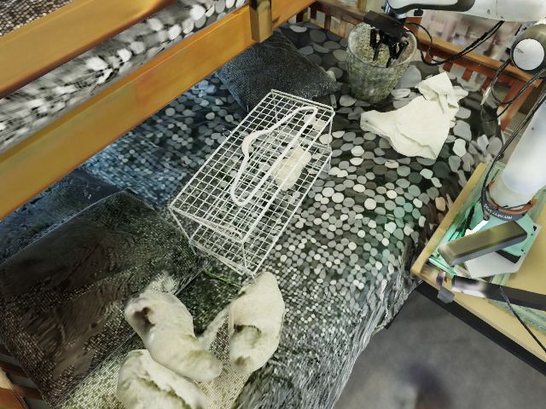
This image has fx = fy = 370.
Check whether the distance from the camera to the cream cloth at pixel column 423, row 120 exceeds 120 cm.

yes

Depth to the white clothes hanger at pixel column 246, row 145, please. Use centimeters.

Roughly 111.3 cm from the viewpoint.

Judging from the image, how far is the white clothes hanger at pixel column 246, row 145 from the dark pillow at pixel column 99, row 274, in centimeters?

Close to 59.4 cm.

